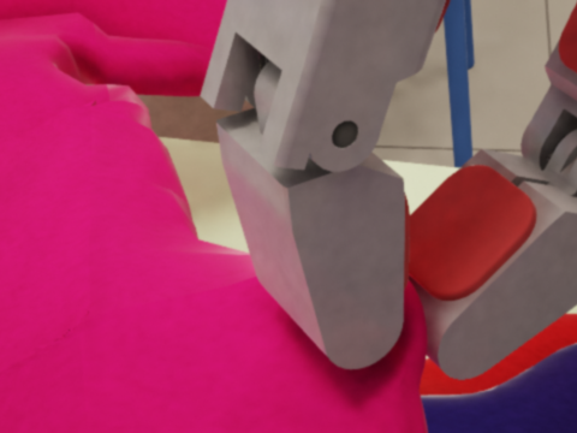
In this image, the depth of point x=261, y=349 is roughly 37.1 centimeters.
In this image, the depth of point x=39, y=129 is roughly 49.4 centimeters.
In this image, the depth of point x=555, y=37 is roughly 219.8 centimeters.
